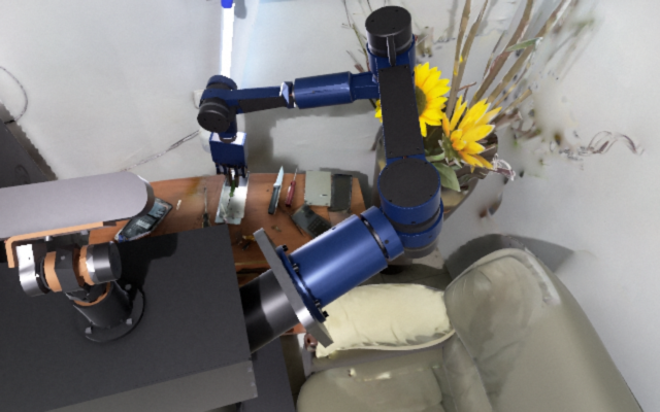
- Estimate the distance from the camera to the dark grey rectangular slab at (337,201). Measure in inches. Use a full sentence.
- Measured from the camera, the dark grey rectangular slab at (337,201) is 48.2 inches away.
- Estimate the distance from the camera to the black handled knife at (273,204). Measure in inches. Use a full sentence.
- Measured from the camera, the black handled knife at (273,204) is 46.7 inches away.
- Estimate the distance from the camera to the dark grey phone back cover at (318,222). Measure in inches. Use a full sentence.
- Measured from the camera, the dark grey phone back cover at (318,222) is 46.4 inches away.
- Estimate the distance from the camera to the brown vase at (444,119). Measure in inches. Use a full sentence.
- Measured from the camera, the brown vase at (444,119) is 44.0 inches away.
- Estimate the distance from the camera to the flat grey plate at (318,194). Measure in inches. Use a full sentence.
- Measured from the camera, the flat grey plate at (318,194) is 48.4 inches away.
